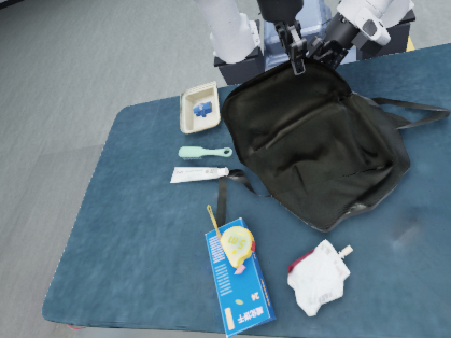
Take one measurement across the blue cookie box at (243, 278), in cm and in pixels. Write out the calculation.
Physical size ≈ 10.1 cm
Edges: (215, 285), (262, 275)
Apparent size = √((262 − 215)² + (285 − 275)²) = 48 px
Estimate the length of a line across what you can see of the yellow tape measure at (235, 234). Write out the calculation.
Physical size ≈ 6.2 cm
Edges: (220, 241), (247, 229)
Apparent size = √((247 − 220)² + (241 − 229)²) = 30 px
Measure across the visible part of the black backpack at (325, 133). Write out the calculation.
Physical size ≈ 39.4 cm
Edges: (245, 83), (400, 180)
Apparent size = √((400 − 245)² + (180 − 83)²) = 183 px
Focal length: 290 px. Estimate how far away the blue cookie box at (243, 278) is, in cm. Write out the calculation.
Depth = focal length × physical size / apparent size = 290 × 10.1 / 48 = 61.0 cm
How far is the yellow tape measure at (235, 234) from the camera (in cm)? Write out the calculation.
Depth = focal length × physical size / apparent size = 290 × 6.2 / 30 = 59.9 cm
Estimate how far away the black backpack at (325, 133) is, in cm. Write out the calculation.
Depth = focal length × physical size / apparent size = 290 × 39.4 / 183 = 62.4 cm
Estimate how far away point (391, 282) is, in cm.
55.3
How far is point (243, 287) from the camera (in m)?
0.581
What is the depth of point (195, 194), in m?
0.797
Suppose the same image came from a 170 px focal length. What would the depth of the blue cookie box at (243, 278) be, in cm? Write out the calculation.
Depth = focal length × physical size / apparent size = 170 × 10.1 / 48 = 35.8 cm
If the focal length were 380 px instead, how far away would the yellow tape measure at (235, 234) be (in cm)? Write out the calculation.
Depth = focal length × physical size / apparent size = 380 × 6.2 / 30 = 78.5 cm
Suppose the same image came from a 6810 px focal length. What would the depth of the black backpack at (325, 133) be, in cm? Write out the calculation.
Depth = focal length × physical size / apparent size = 6810 × 39.4 / 183 = 1466.2 cm
